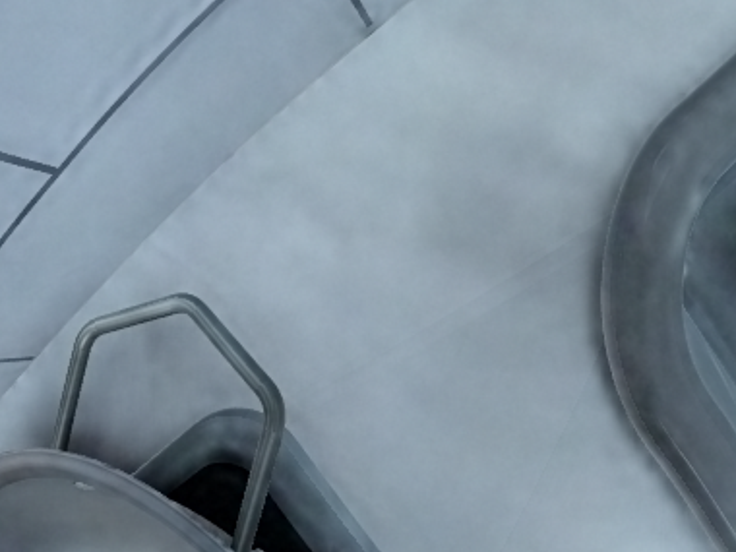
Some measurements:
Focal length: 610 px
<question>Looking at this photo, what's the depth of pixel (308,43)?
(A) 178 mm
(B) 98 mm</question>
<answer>(B) 98 mm</answer>
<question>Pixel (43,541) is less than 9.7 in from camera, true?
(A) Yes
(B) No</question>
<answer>(A) Yes</answer>
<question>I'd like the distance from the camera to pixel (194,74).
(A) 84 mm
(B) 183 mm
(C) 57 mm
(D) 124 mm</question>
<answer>(A) 84 mm</answer>
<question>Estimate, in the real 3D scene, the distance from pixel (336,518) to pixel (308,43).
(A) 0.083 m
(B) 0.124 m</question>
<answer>(A) 0.083 m</answer>
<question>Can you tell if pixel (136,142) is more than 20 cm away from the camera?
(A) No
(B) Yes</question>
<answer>(A) No</answer>
